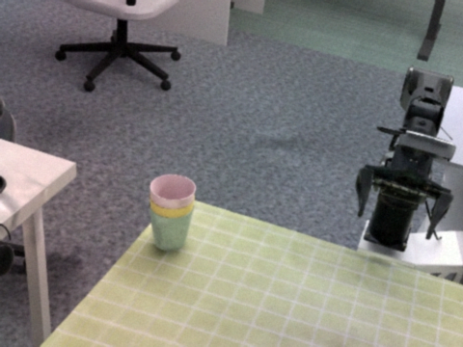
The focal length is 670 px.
Edge to edge, how wide is the pink cup at pixel <177, 193>?
[A] 74 millimeters
[B] 19 millimeters
[C] 37 millimeters
Answer:
[A]
I'd like the distance from the camera to the yellow cup at pixel <176, 213>.
[A] 2445 millimeters
[B] 1128 millimeters
[C] 11476 millimeters
[D] 5297 millimeters
Answer:
[B]
What distance is there between the green cup at pixel <169, 227> and the pink cup at pixel <177, 193>?
[A] 36 millimeters
[B] 72 millimeters
Answer:
[B]
